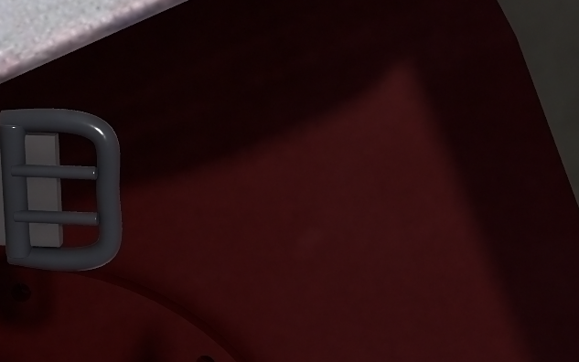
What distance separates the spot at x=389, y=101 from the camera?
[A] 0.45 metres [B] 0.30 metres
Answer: A
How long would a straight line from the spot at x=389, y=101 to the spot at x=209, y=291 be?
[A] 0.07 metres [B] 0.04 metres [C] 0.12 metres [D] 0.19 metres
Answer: C
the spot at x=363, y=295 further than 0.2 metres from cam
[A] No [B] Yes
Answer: B
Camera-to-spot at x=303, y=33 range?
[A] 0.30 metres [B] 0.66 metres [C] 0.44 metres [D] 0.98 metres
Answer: C
